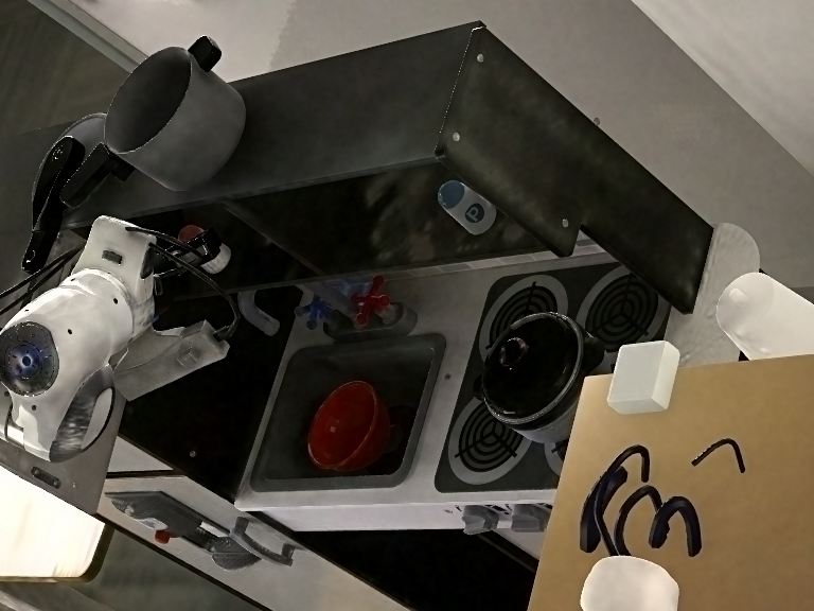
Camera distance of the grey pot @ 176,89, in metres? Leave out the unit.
2.13
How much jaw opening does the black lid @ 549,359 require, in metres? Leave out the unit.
0.12
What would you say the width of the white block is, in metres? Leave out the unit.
0.04
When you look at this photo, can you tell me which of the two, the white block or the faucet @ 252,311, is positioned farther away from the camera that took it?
faucet
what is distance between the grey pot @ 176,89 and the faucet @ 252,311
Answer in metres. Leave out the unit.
0.30
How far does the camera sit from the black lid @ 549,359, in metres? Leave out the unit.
2.06
